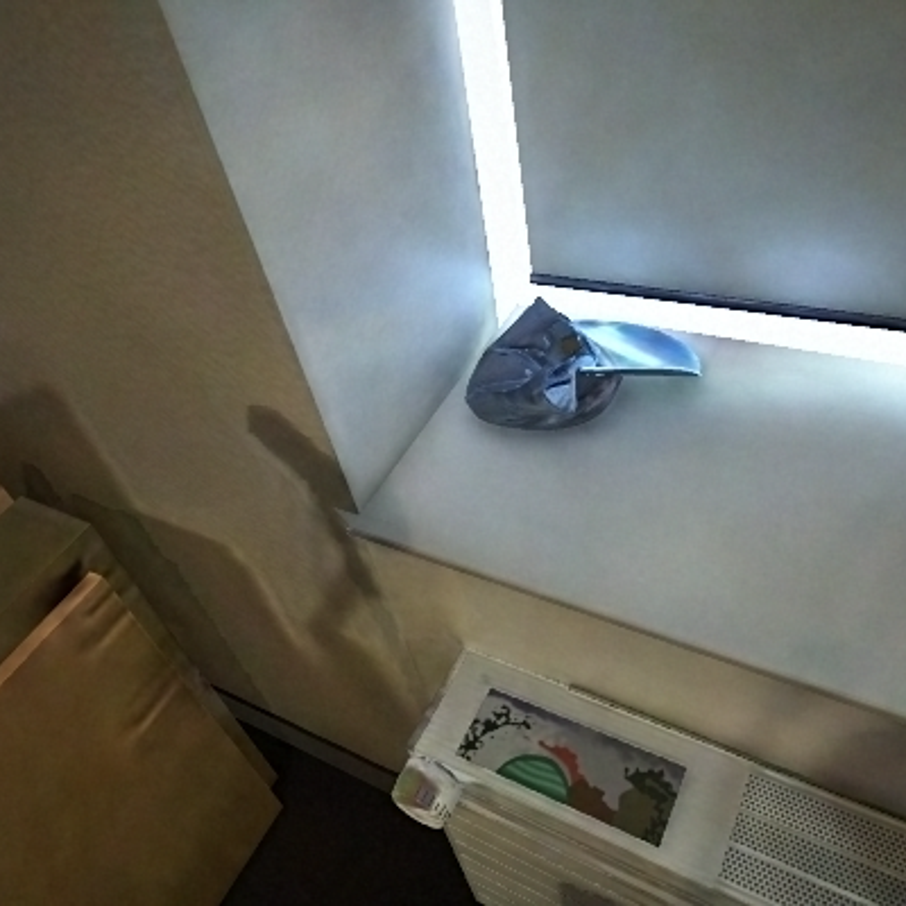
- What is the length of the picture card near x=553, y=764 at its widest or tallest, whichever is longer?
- 0.198m
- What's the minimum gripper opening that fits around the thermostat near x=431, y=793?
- 0.059m
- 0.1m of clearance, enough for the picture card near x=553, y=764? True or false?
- true
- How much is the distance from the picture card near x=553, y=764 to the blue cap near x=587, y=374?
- 0.364m
